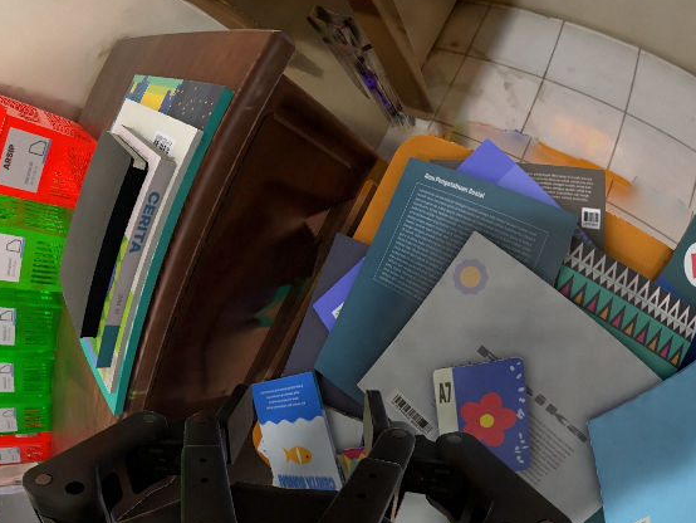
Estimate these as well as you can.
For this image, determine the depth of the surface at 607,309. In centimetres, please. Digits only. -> 22
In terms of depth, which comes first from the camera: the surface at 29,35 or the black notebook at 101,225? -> black notebook at 101,225
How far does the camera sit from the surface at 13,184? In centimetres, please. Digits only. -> 23
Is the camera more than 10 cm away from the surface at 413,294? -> Yes
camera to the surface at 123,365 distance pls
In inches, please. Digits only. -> 8
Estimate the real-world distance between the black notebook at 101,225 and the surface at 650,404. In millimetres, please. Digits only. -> 413
